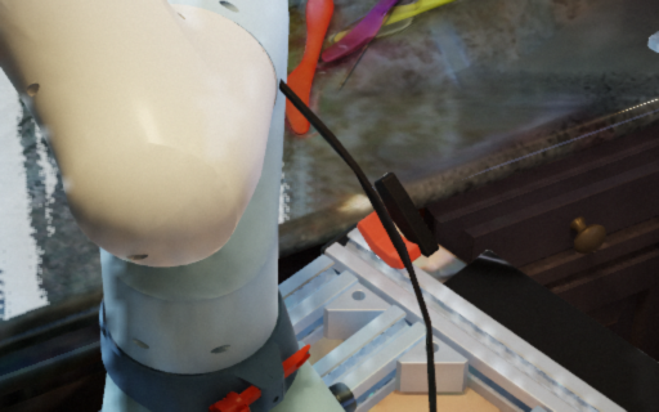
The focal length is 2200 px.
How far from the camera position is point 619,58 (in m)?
1.863

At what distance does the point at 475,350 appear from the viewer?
1.587 meters

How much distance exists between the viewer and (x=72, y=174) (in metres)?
1.180

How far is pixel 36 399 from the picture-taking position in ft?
5.667

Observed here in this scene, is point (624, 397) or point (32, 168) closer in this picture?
point (624, 397)

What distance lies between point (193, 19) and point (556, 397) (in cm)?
47.9

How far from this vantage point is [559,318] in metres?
1.652

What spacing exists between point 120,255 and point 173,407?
199 mm

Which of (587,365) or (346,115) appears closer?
(587,365)

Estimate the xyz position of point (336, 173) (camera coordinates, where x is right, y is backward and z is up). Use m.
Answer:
(0.006, -1.756, 0.026)

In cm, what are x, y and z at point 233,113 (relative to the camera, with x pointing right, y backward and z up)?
(-5.2, -119.2, 5.0)

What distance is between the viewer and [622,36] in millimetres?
1883

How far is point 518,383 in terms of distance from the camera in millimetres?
1565

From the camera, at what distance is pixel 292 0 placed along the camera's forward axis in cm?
190.7

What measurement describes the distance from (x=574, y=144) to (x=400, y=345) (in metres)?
0.300

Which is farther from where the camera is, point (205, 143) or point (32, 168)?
point (32, 168)

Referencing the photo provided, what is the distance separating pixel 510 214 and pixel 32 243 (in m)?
0.422
